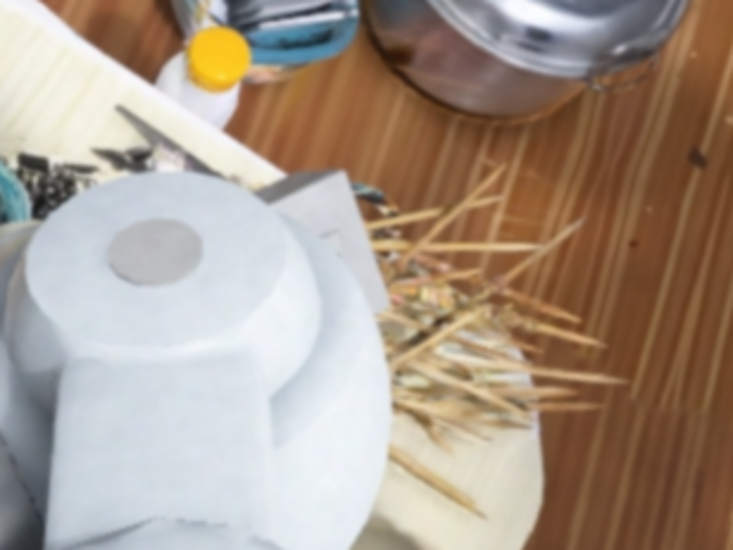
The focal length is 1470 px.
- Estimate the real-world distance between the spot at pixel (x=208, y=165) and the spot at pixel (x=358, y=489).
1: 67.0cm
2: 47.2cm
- 2: 47.2cm
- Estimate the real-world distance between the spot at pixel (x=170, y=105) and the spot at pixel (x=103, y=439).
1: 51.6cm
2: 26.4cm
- 1: 51.6cm
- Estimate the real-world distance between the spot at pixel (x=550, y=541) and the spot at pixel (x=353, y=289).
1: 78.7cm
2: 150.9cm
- 1: 78.7cm
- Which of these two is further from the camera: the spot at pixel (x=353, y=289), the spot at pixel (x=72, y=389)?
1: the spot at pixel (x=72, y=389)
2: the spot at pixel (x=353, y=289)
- 2: the spot at pixel (x=353, y=289)
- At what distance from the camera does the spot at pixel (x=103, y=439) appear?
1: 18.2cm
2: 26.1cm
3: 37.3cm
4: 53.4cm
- 2: 26.1cm
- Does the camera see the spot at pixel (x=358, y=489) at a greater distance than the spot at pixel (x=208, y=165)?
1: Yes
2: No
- 2: No
